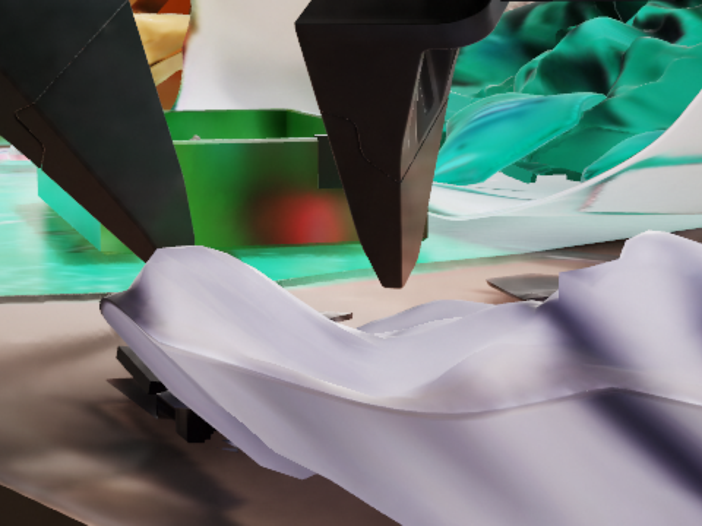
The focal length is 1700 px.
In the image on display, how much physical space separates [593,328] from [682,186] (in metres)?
0.234

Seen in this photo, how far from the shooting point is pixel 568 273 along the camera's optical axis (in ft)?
0.665

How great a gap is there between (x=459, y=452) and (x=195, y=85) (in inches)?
20.76

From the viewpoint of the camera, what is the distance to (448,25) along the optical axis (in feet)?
0.802

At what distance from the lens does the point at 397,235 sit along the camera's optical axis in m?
0.296

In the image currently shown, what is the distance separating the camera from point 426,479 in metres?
0.187

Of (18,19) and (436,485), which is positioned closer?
(436,485)

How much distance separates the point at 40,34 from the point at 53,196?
0.208 meters

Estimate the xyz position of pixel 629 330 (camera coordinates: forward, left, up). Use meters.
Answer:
(0.193, -0.032, -0.008)

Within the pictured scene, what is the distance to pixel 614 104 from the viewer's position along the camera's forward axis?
56.2 centimetres

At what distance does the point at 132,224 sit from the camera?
316 millimetres

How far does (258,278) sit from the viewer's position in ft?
0.713

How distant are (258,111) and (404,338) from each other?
345mm

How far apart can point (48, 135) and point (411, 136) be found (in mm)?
65

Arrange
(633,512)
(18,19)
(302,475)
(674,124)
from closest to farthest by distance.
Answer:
(633,512), (302,475), (18,19), (674,124)

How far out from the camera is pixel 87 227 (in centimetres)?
43.1

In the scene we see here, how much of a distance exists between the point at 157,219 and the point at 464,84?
410 millimetres

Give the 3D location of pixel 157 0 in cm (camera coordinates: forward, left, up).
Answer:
(74.8, 8.5, 11.5)

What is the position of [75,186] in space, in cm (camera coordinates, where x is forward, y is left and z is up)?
(30.9, 5.0, 1.4)

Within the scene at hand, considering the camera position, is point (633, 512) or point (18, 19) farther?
point (18, 19)

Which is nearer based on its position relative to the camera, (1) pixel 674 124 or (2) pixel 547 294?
(2) pixel 547 294

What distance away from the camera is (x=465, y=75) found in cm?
72.2

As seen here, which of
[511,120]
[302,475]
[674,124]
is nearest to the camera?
[302,475]
